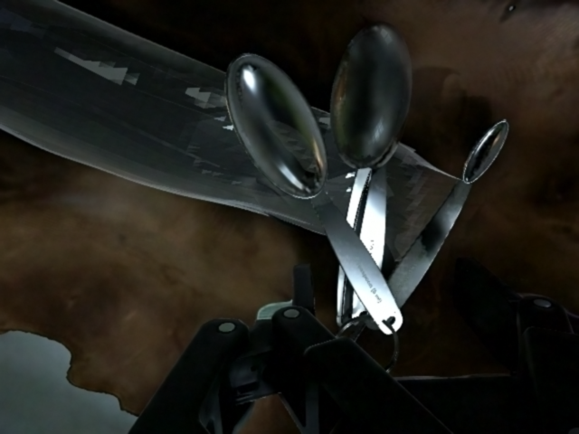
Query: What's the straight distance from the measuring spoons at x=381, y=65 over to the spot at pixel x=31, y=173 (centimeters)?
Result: About 12.2cm
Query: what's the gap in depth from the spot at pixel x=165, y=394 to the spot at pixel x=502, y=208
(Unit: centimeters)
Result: About 6.8cm
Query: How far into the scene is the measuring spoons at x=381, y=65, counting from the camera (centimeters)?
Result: About 12.2cm
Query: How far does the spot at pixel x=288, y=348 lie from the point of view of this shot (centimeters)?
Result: About 10.8cm
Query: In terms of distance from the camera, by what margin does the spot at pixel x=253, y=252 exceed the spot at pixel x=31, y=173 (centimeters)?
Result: About 4.5cm
